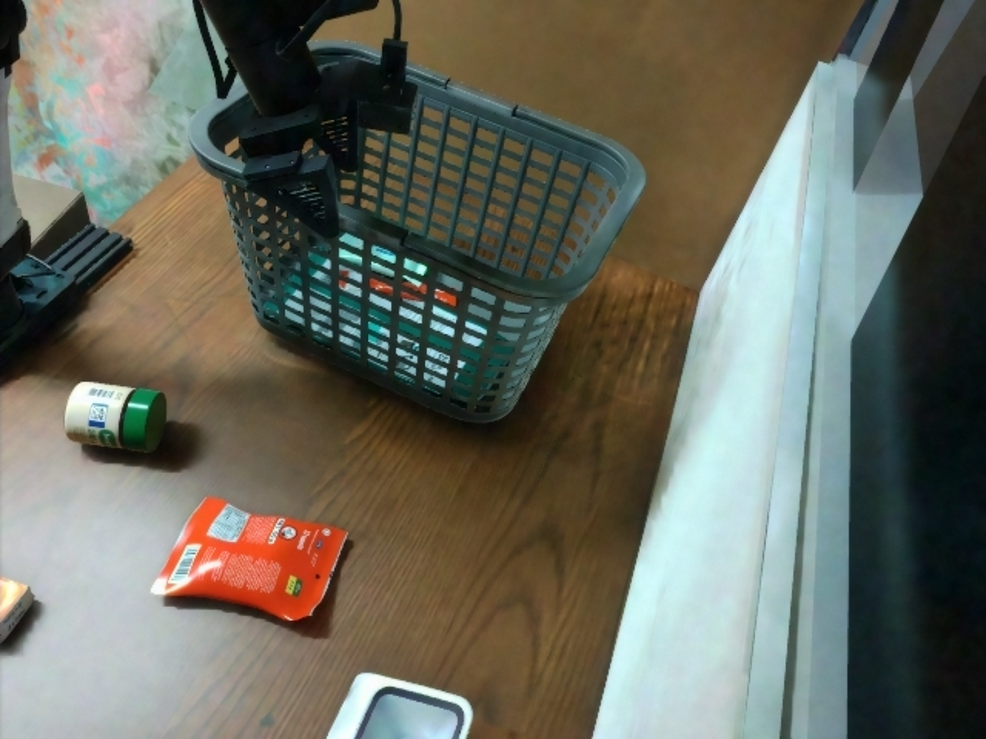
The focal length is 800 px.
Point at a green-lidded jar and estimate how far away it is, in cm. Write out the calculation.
Location: (83, 424)
Edge pixels: (94, 444), (102, 383)
Apparent span = sqrt((102 - 94)^2 + (444 - 383)^2) = 62 px
True span ≈ 6.4 cm
Depth = focal length * true span / apparent span = 800 * 6.4 / 62 = 82.6 cm
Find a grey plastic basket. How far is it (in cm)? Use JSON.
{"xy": [543, 304], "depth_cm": 74.0}
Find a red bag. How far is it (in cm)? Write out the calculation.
Location: (287, 588)
Edge pixels: (175, 543), (329, 581)
Apparent span = sqrt((329 - 175)^2 + (581 - 543)^2) = 159 px
True span ≈ 15.5 cm
Depth = focal length * true span / apparent span = 800 * 15.5 / 159 = 78.0 cm
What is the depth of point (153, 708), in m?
0.69
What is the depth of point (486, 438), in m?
0.96
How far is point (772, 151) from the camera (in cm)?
104.0
